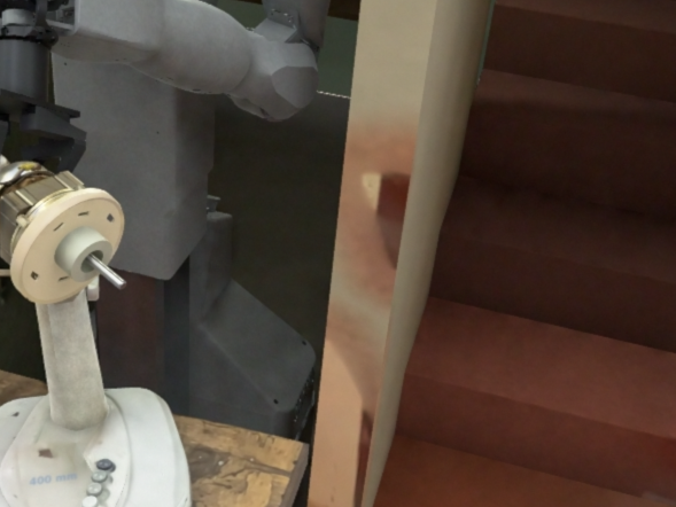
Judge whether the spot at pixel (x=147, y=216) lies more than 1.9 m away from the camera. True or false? false
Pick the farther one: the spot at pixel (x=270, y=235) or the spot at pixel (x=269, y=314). The spot at pixel (x=270, y=235) is more distant.
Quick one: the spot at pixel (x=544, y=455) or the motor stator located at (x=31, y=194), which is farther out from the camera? That would be the spot at pixel (x=544, y=455).
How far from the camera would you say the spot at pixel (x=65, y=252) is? The spot at pixel (x=65, y=252) sits about 0.76 m away.
